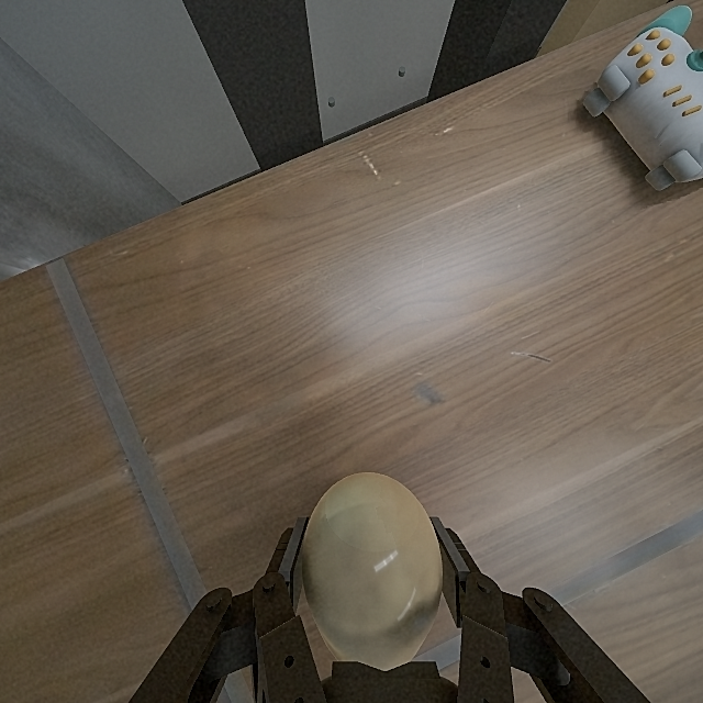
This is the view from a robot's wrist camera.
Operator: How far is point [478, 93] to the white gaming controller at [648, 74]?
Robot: 0.128 meters
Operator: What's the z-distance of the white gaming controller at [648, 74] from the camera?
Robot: 0.177 meters
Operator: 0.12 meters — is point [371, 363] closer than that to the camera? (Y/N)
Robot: N
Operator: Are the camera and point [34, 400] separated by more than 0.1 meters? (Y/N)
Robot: Y
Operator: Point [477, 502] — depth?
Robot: 0.196 meters
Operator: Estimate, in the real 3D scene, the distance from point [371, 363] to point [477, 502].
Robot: 0.160 meters
